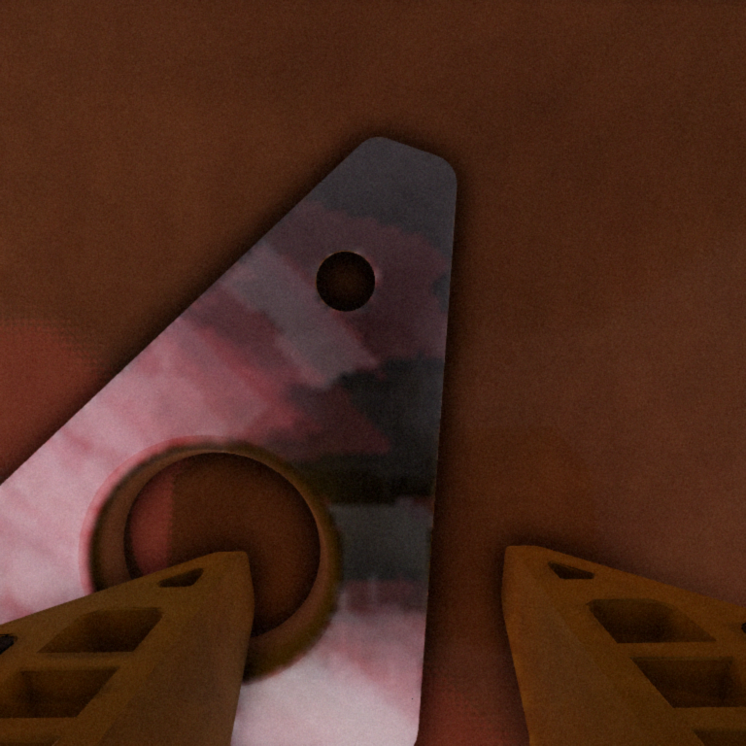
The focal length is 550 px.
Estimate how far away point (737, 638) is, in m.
0.062
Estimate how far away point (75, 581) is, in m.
0.092
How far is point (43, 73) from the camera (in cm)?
8.9
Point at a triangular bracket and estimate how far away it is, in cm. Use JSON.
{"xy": [378, 415], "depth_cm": 8.7}
